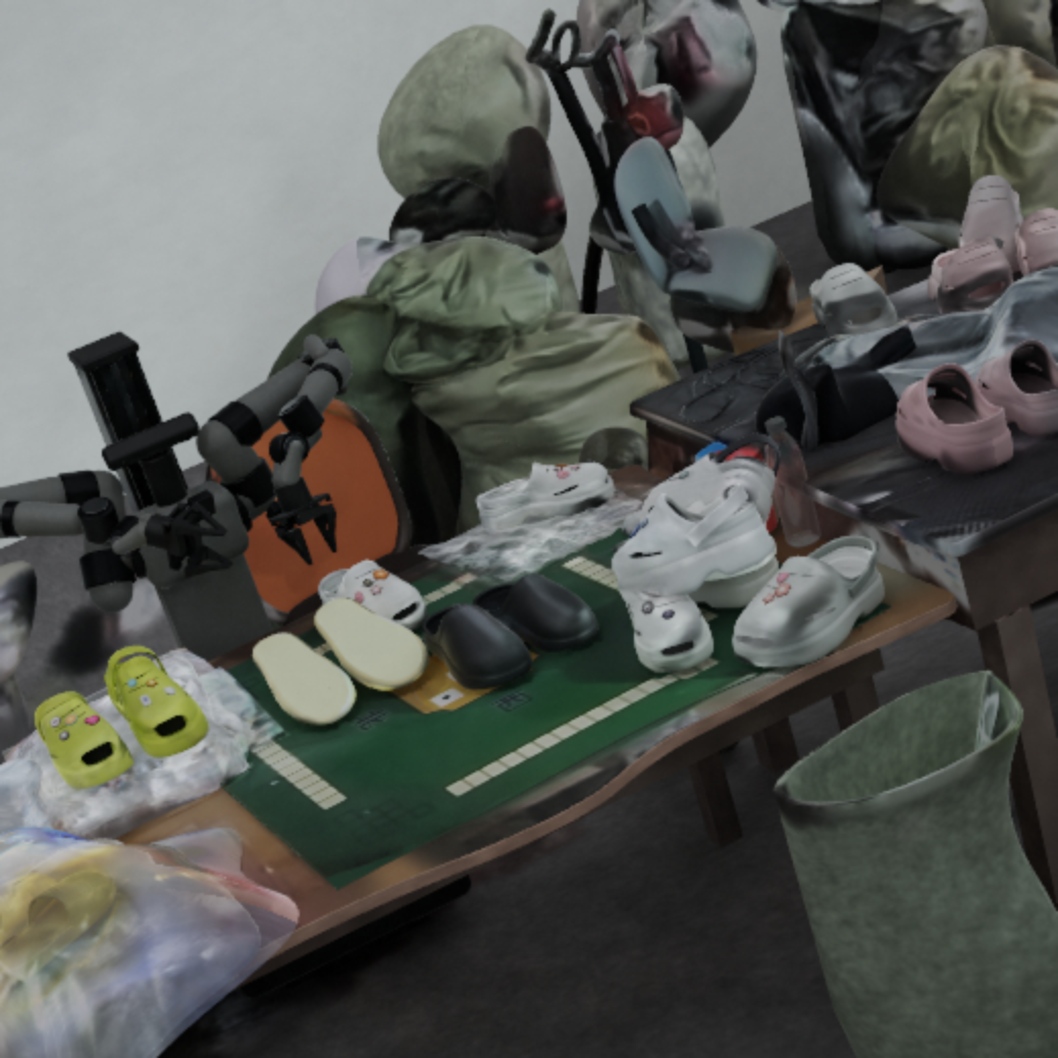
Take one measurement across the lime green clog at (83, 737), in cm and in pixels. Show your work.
Actual span ~ 10.8 cm
Opposite edges: (50, 754), (109, 724)
Span in pixels = sqrt((109 - 50)**2 + (754 - 724)**2) = 66 px
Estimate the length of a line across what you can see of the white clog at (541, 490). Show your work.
Actual span ~ 25.2 cm
Opposite edges: (477, 504), (611, 477)
Span in pixels = sqrt((611 - 477)**2 + (504 - 477)**2) = 137 px
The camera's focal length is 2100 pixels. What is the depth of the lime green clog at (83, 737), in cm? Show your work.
Distance = focal length * actual span / span in pixels = 2100 * 10.8 / 66 = 343.6 cm
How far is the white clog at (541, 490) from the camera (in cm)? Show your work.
Distance = focal length * actual span / span in pixels = 2100 * 25.2 / 137 = 386.3 cm
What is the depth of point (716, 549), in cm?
319.6
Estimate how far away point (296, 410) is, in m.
3.65
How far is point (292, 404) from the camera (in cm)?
365.2
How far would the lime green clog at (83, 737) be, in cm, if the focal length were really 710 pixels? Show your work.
Distance = focal length * actual span / span in pixels = 710 * 10.8 / 66 = 116.2 cm
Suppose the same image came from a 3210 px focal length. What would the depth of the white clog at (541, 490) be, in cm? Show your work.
Distance = focal length * actual span / span in pixels = 3210 * 25.2 / 137 = 590.5 cm
